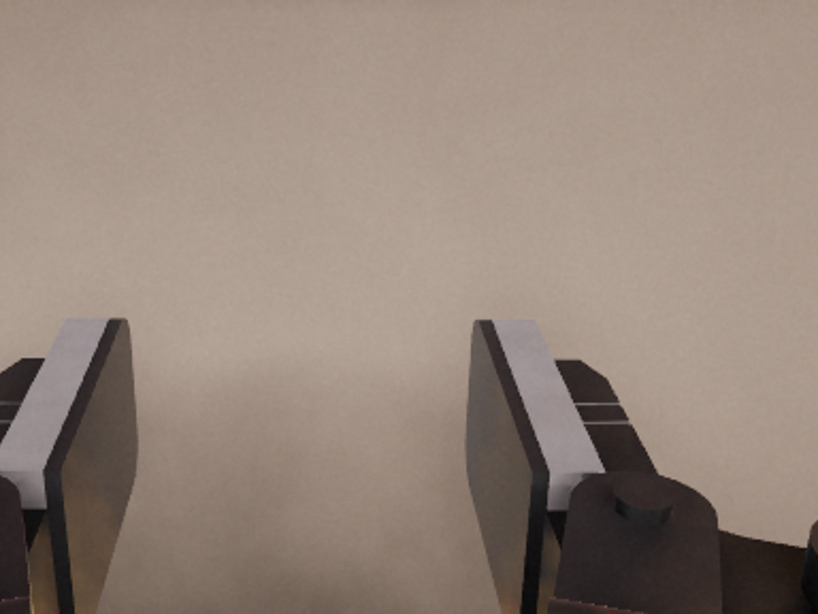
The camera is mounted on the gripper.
How far vertically does the spot at pixel (339, 47) sit from the gripper's forward line, in the gripper's own frame? Answer in m. Use signs: + is up.
+0.030
Distance, please: fingertips to the spot at pixel (682, 73). Answer in m.
0.092
How far is the spot at pixel (433, 333) from the end of the gripper fingers? Answer in m.
0.051
How far sideways must you move the gripper to be aligned with the spot at pixel (339, 47)? Answer in m. Count right as positive.
+0.006
